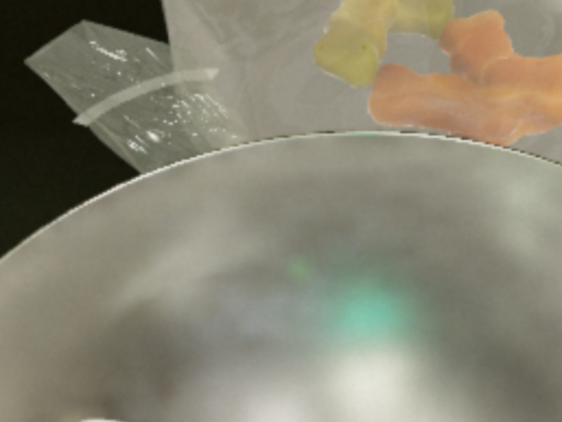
Now find how far the surface at column 36, row 353 is from the surface at column 416, row 138. Measure in cm. Leave out the unit. 6.1
Quick one: depth of the surface at column 36, row 353? Measure in cm. Leave out the unit. 24.0
Estimate the camera's range to the surface at column 431, row 263. Measure in cm. Leave out the unit. 25.2
Guess how far the surface at column 92, row 399 is from the lens. Measure in cm. Leave out the unit. 24.8
The surface at column 416, row 138 — depth? Measure in cm. Leave out the unit. 23.9
